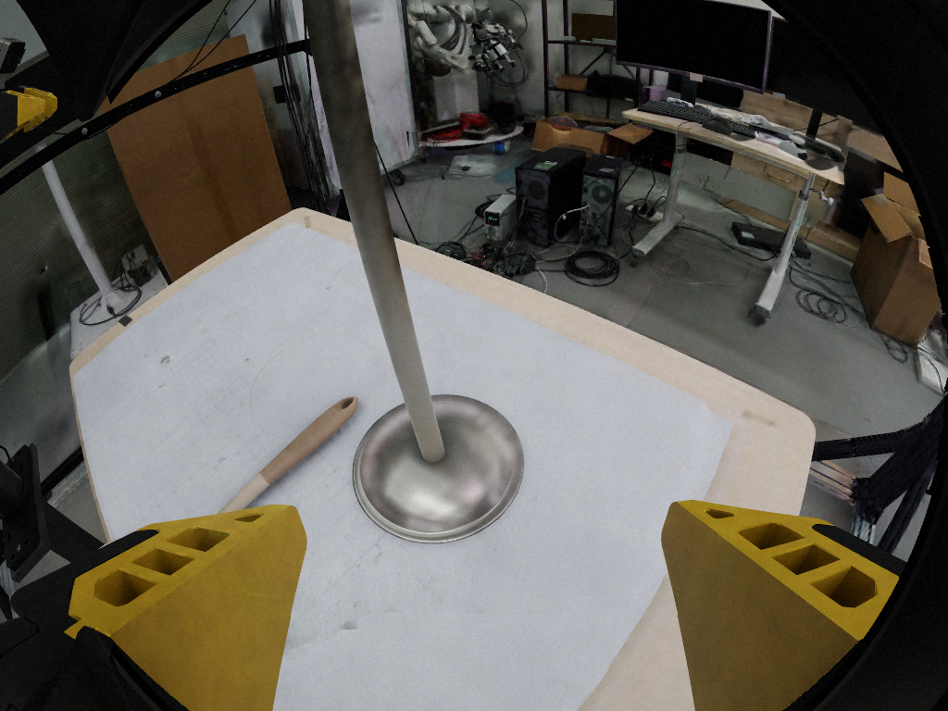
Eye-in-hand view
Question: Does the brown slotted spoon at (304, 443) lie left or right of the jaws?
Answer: left

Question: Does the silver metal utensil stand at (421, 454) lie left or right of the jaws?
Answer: left

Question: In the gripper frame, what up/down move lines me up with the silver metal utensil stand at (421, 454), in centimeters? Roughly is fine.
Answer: down by 14 cm

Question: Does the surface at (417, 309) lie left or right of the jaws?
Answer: left

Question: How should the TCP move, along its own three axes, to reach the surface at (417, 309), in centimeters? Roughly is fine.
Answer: left by 8 cm; down by 7 cm; forward by 42 cm

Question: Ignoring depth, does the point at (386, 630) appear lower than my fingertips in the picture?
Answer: yes

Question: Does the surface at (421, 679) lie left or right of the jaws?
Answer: left

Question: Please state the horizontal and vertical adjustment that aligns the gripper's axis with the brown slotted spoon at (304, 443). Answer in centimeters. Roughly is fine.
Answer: left by 16 cm; down by 14 cm

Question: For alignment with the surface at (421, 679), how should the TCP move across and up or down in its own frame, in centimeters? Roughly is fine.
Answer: left by 4 cm; down by 22 cm

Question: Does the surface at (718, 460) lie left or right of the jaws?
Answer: right

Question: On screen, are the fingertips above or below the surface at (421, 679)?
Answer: above

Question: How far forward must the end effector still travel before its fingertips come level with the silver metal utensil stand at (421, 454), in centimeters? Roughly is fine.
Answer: 21 cm

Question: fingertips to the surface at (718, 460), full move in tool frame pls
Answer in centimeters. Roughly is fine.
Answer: right by 22 cm; down by 14 cm; forward by 20 cm

